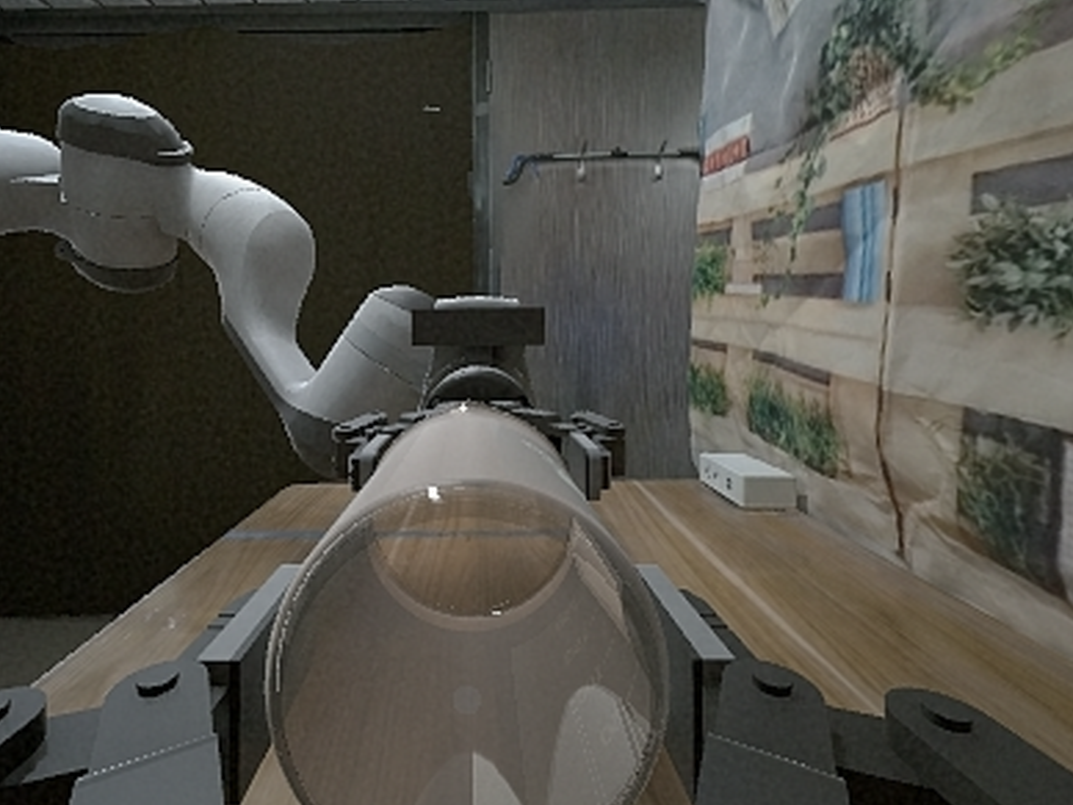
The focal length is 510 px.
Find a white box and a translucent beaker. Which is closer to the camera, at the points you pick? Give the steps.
White box: pixel (764, 485), depth ≈ 67.7 cm
Translucent beaker: pixel (438, 612), depth ≈ 8.3 cm
Comparison: 8.3 < 67.7
Closer: translucent beaker
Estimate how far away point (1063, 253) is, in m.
0.36
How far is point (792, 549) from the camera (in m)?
0.56
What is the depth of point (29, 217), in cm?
54.4
